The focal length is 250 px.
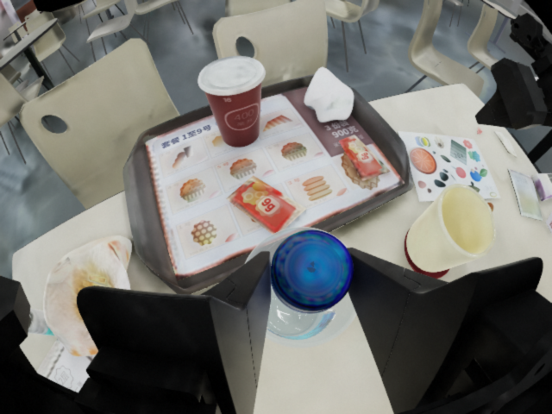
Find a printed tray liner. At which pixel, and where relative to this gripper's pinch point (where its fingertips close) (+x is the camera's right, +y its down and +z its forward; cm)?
(282, 151), offset (-0.2, -11.0, 27.6)

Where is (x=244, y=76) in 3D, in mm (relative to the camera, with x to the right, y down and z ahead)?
(-40, -166, 290)

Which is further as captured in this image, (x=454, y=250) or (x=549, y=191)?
(x=549, y=191)

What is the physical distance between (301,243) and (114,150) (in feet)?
2.143

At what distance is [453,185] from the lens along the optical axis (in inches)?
9.60

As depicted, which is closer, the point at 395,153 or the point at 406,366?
the point at 406,366

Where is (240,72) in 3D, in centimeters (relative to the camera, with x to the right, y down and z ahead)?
(-4.6, -17.4, 29.4)

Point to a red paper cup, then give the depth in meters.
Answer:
(246, 115), 0.327 meters

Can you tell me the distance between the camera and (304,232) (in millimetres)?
97

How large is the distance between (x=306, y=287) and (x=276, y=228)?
0.786ft

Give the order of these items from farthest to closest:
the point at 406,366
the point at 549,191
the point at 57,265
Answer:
the point at 549,191, the point at 57,265, the point at 406,366

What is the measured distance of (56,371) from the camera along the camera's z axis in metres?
0.224

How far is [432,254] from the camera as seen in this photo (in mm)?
254

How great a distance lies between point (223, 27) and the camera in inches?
15.99

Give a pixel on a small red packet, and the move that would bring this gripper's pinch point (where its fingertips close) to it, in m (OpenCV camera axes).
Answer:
(273, 203), offset (-0.015, -0.028, 0.227)

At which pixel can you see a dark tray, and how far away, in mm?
(151,251), 306 mm

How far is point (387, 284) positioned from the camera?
2.67 inches

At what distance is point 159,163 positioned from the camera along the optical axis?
382 millimetres

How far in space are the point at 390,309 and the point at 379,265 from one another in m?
0.018

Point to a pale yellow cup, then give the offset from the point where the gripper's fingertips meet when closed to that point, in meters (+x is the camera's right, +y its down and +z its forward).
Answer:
(467, 231), offset (0.246, 0.009, 0.162)

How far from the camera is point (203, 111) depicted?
420mm

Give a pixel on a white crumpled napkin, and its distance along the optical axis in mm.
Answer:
(329, 90), 406 mm

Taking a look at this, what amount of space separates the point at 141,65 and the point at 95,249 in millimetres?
399
